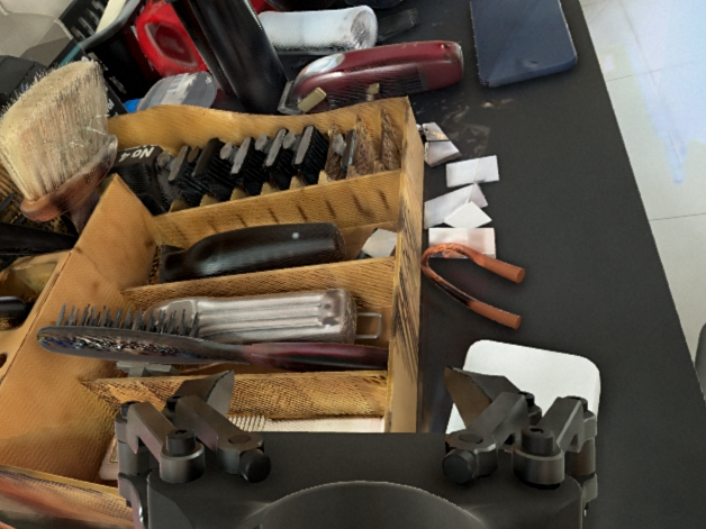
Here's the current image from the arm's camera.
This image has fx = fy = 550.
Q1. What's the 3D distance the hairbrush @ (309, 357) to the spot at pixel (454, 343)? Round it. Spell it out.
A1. Nine centimetres

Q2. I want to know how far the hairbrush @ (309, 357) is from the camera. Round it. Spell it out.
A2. Thirty-four centimetres

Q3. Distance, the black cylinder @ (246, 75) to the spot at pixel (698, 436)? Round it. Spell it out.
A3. Forty-six centimetres

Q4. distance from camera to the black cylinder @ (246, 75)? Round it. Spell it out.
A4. Fifty-four centimetres

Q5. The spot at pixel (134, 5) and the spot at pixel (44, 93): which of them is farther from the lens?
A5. The spot at pixel (134, 5)

